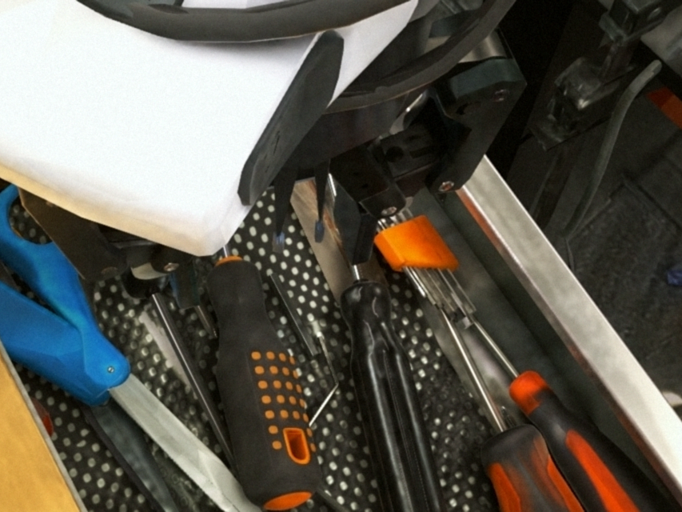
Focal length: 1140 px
Work out how far the black handled screwdriver at (386, 413) is from the camera's viewpoint.
(a) 146.9 cm
(b) 81.0 cm
(c) 44.7 cm
c

Estimate depth: the orange bit holder at (403, 245).
(a) 20.9 cm
(b) 31.5 cm
(c) 47.4 cm
(d) 71.4 cm
c

Do you think pixel (373, 297) or pixel (566, 198) is closer to the camera?
(a) pixel (566, 198)
(b) pixel (373, 297)
b

What depth does the camera see pixel (255, 263) at?
(a) 171.7 cm
(b) 92.4 cm
(c) 319.2 cm
(d) 49.7 cm
d

Who's closer to the camera, pixel (253, 455) or pixel (463, 222)?
(a) pixel (253, 455)
(b) pixel (463, 222)
a

Please estimate how far the black handled screwdriver at (386, 413) lies from the orange bit holder at (403, 245).
(a) 7.2 cm
(b) 3.7 cm
a

